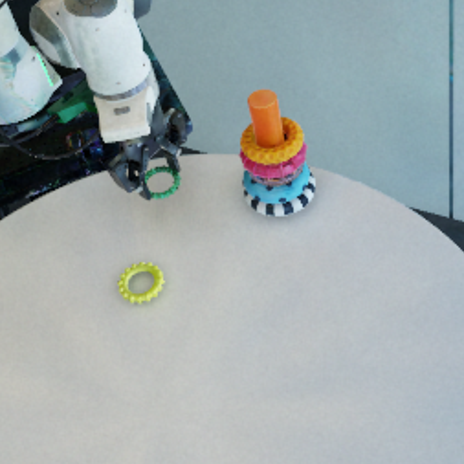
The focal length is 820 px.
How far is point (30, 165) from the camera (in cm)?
149.1
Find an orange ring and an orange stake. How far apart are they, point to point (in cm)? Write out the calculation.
Orange ring: pixel (296, 145), depth ≈ 113.4 cm
Orange stake: pixel (270, 121), depth ≈ 111.4 cm
Gap in the image plane ≈ 5.1 cm
Depth gap = 113.4 - 111.4 = 2.0 cm
Total distance = sqrt(gap in the image plane^2 + depth gap^2) = sqrt(5.1^2 + 2.0^2) = 5.5 cm
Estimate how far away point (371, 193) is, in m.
1.194
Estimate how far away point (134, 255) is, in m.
1.221
